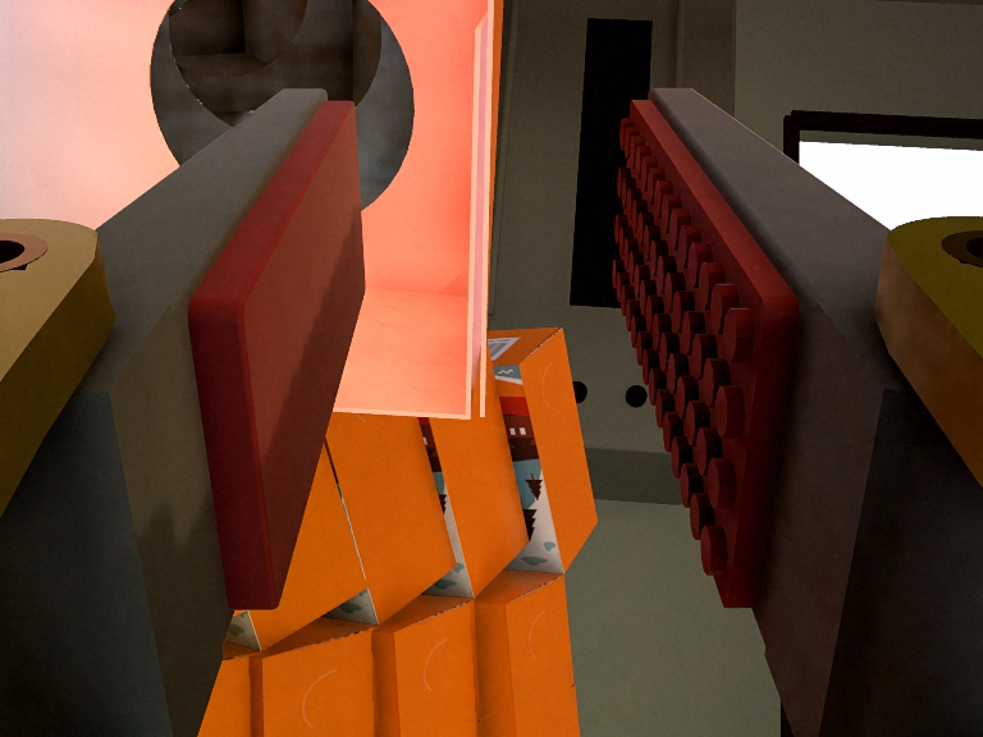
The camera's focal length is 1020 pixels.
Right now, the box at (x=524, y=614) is 29.4cm from the gripper tips.
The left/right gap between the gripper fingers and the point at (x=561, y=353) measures 3.2cm right.
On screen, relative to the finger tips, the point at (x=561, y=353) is lower.
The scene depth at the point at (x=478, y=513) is 38.1cm.
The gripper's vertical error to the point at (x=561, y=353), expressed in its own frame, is 14.7cm down.
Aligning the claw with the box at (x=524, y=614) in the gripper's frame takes 1.4cm right and 21.8cm down.
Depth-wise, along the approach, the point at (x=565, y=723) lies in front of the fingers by 19.4cm.
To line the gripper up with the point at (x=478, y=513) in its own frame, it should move 0.3cm left and 18.4cm down.
